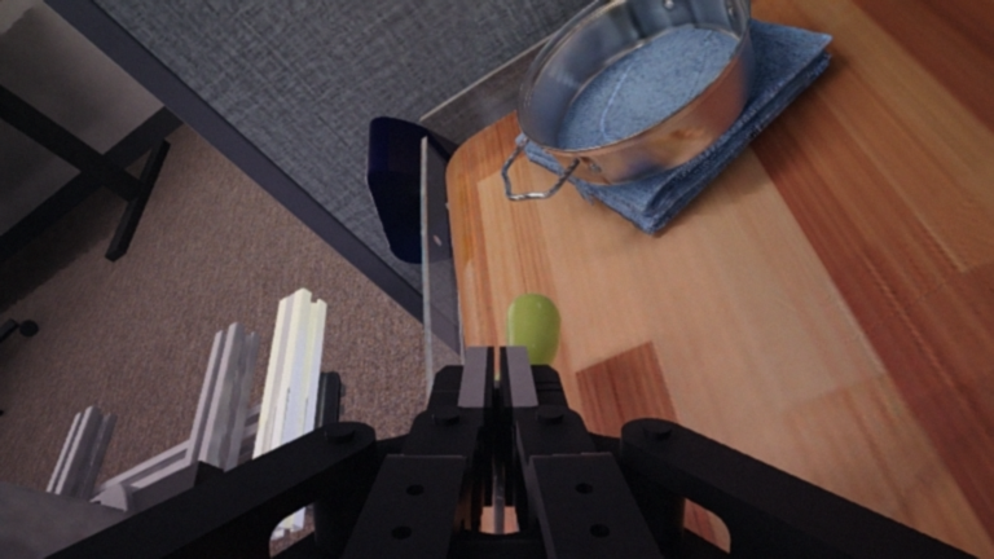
<question>What is the Euclidean distance from the gripper fingertips to the blue cloth seen at x=774, y=78? Use millimeters.</question>
<answer>roughly 169 millimeters</answer>
<question>how far to strafe and how far to raise or lower to aim at the steel pot seen at x=579, y=48
Use millimeters.</question>
<answer>right by 39 millimeters and up by 95 millimeters</answer>
<question>Can you tell how far the steel pot seen at x=579, y=48 is from the camera? Use millimeters.</question>
<answer>roughly 293 millimeters</answer>
